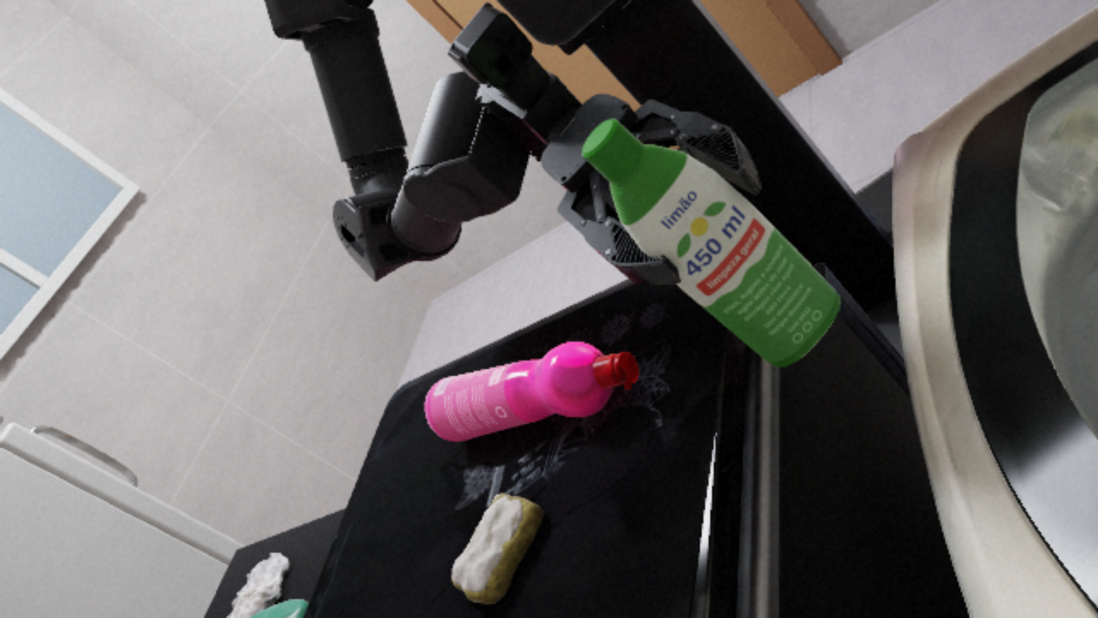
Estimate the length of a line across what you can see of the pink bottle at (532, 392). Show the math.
Actual span ≈ 5.8 cm
Edge pixels: (523, 360), (540, 418)
Span in the image = √((540 − 523)² + (418 − 360)²) = 60 px
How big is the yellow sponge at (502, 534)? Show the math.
Actual span ≈ 9.5 cm
Edge pixels: (469, 598), (521, 498)
Span in the image = √((521 − 469)² + (598 − 498)²) = 113 px
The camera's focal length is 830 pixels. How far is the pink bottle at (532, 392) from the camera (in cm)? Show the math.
Distance = focal length × actual span / span in the image = 830 × 5.8 / 60 = 80.2 cm
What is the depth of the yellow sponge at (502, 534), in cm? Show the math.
Distance = focal length × actual span / span in the image = 830 × 9.5 / 113 = 69.8 cm
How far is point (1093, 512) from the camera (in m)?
0.455
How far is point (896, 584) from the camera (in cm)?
75.0
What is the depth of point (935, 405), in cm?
59.0
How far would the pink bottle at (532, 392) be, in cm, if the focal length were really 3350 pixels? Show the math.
Distance = focal length × actual span / span in the image = 3350 × 5.8 / 60 = 323.8 cm
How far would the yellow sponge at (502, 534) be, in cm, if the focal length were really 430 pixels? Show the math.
Distance = focal length × actual span / span in the image = 430 × 9.5 / 113 = 36.2 cm
